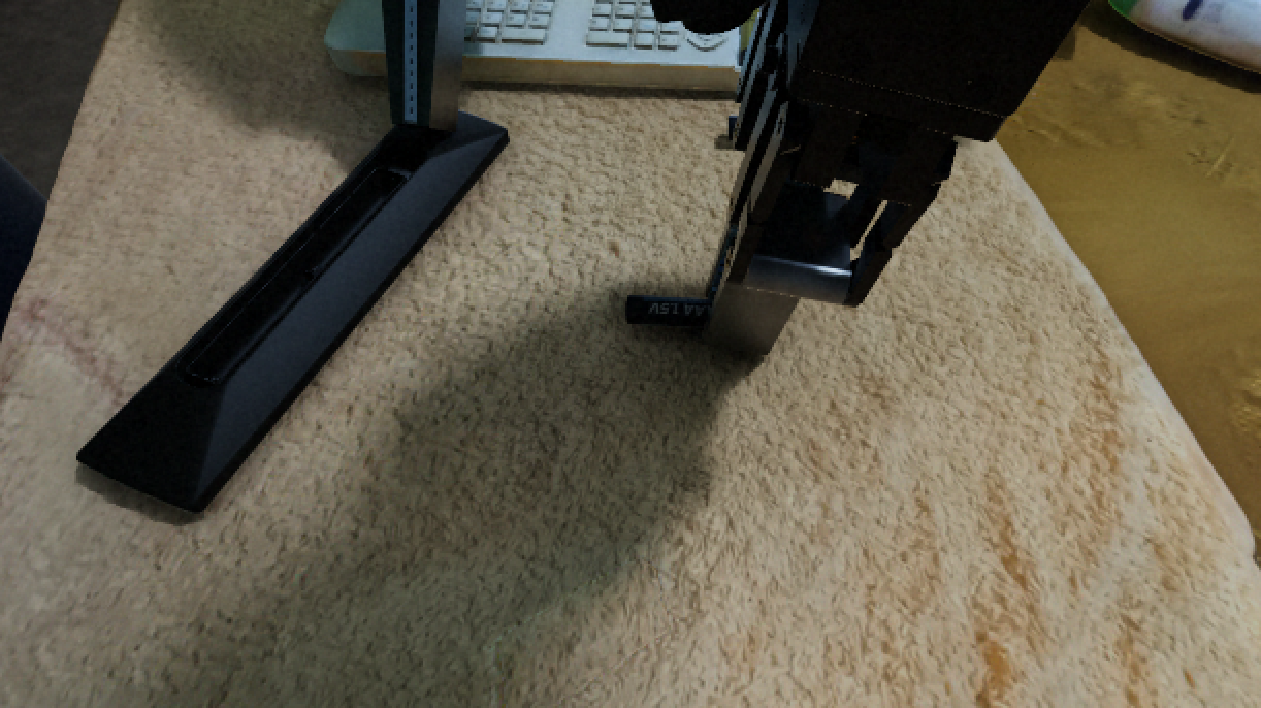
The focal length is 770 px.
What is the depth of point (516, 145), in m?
0.318
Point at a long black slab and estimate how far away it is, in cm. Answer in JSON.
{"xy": [407, 168], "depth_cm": 29.3}
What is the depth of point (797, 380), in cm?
25.9
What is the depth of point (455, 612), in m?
0.215
